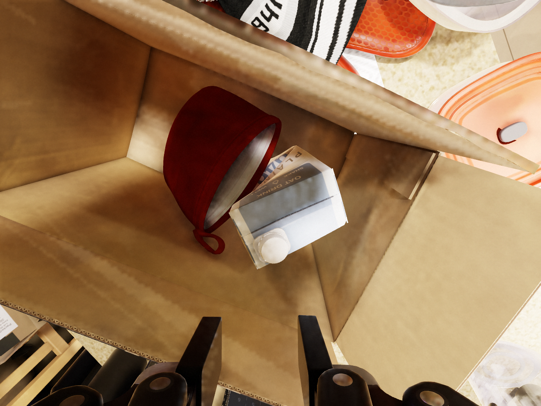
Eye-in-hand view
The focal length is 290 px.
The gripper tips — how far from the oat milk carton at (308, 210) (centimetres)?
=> The Euclidean distance from the gripper fingertips to the oat milk carton at (308, 210) is 15.2 centimetres.
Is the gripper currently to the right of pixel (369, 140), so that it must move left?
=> no
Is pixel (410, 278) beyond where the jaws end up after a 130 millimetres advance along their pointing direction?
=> no
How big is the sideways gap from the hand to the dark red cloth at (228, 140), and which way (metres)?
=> The side-to-side move that centers the gripper on the dark red cloth at (228, 140) is 0.036 metres left.
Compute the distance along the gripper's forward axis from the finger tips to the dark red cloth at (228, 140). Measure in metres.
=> Only counting the approach direction, the dark red cloth at (228, 140) is forward of the fingertip plane by 0.176 metres.
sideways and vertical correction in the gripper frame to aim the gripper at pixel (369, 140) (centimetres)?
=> In the gripper's frame, pointing the fingers straight at pixel (369, 140) calls for a shift of 11.9 centimetres right and 11.5 centimetres up.
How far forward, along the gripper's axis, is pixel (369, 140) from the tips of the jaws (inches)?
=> In the pointing direction, the distance still to close between the jaws and pixel (369, 140) is 9.1 inches.
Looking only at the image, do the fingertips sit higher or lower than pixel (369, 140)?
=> In the image, the fingertips appear lower than pixel (369, 140).
